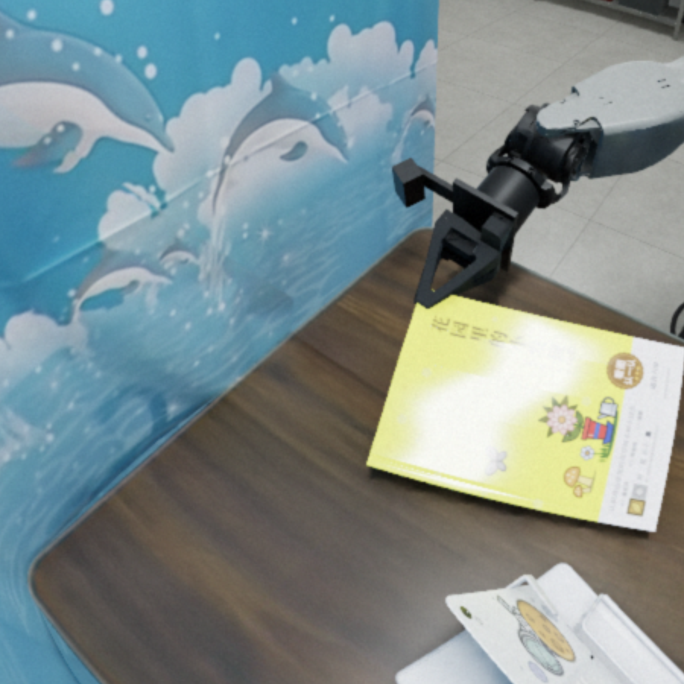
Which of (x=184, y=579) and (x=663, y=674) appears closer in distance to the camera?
(x=663, y=674)

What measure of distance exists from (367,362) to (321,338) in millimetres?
57

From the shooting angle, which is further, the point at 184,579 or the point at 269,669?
the point at 184,579

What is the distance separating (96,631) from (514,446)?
37.8 cm

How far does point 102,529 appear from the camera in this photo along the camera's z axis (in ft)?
1.605

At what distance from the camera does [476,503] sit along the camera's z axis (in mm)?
484

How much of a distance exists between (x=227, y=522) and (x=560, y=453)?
281 millimetres

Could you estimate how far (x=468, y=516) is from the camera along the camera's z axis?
47.8 cm

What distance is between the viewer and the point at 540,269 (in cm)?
169.3

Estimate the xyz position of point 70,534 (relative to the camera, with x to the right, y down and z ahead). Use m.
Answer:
(-0.246, 0.179, 0.486)

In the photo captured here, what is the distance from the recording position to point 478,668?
393mm

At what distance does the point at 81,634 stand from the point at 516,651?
347mm

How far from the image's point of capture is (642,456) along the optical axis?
1.438 ft

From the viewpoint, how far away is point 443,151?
2139 mm

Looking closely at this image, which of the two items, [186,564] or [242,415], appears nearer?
[186,564]

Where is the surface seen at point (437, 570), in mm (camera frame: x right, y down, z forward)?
(69, 185, 450)

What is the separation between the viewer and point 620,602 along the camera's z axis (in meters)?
0.409

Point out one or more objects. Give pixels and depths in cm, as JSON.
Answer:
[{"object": "picture book", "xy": [519, 429], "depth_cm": 46.8}]
